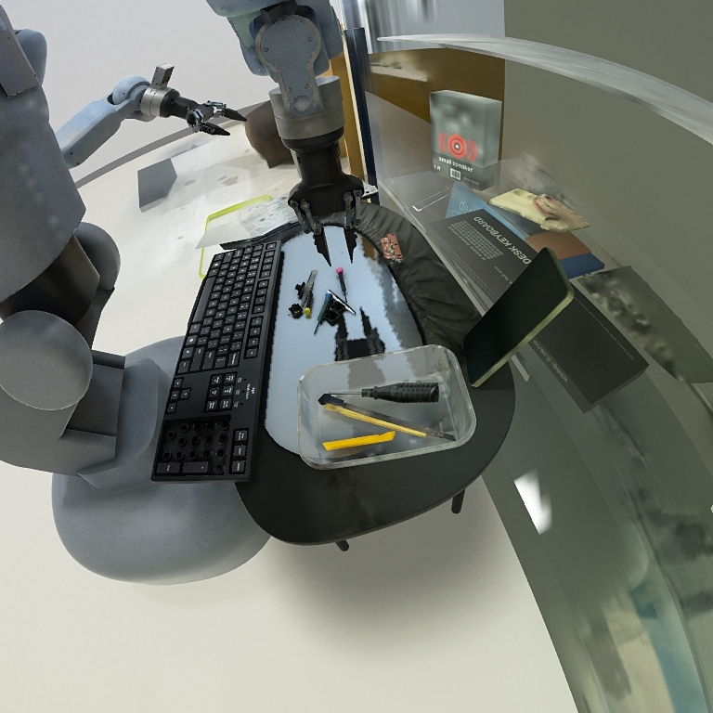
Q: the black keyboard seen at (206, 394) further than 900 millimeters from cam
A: Nope
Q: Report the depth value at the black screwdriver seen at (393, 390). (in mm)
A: Approximately 386 millimeters
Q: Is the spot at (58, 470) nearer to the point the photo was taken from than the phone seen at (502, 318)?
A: Nope
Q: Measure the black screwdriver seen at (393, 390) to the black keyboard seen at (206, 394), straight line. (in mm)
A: Approximately 230 millimeters
